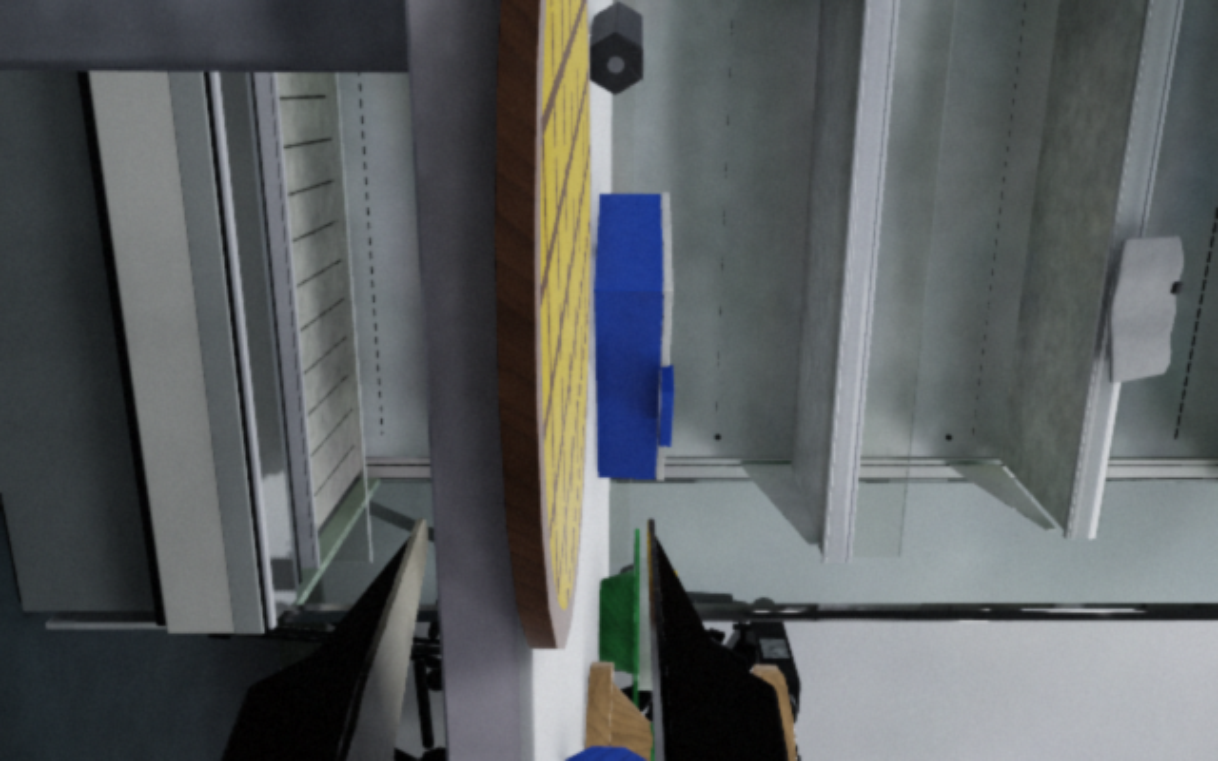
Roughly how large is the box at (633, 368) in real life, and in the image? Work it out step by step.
Physical size ≈ 14.3 cm
Edges: (633, 194), (633, 477)
Size in the image = 477 - 194 = 283 px
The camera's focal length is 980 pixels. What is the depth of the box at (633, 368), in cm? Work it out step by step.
Distance from the camera = focal length * physical size / size in the image = 980 * 14.3 / 283 = 49.5 cm
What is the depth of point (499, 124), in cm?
12.1
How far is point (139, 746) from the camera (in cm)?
148.4
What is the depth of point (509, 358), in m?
0.125
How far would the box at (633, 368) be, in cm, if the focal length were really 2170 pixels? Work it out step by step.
Distance from the camera = focal length * physical size / size in the image = 2170 * 14.3 / 283 = 109.7 cm
